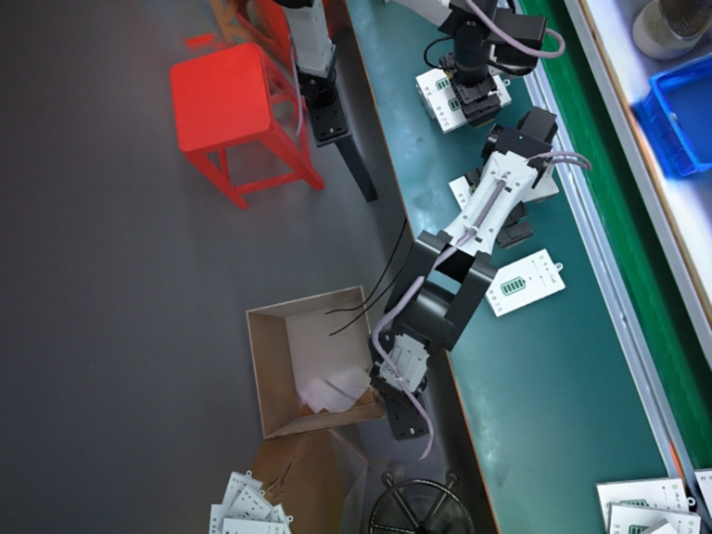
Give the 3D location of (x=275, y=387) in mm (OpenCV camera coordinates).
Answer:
(-251, 376, 1471)

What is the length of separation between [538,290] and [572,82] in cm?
43.2

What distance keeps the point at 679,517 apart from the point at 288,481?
0.840 meters

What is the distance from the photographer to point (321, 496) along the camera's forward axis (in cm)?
119.9

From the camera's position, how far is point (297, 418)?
160.2cm

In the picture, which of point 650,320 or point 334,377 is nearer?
point 650,320

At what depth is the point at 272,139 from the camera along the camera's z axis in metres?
1.363

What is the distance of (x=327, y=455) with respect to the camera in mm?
1255

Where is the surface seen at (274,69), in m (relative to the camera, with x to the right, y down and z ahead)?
(-0.255, -0.621, 1.474)

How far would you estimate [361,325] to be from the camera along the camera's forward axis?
1.648 meters

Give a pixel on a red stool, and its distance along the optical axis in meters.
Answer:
(206, 119), 1.341 meters

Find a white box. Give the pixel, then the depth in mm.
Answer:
[247, 505], 1068 mm

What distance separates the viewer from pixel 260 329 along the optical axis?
56.84 inches

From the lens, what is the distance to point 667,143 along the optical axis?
2.120ft

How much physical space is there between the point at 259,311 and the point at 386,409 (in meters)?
0.632

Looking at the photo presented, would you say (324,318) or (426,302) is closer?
(426,302)

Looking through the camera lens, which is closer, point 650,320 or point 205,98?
point 650,320

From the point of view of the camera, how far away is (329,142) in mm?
997

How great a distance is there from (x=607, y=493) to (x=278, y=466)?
0.784 meters
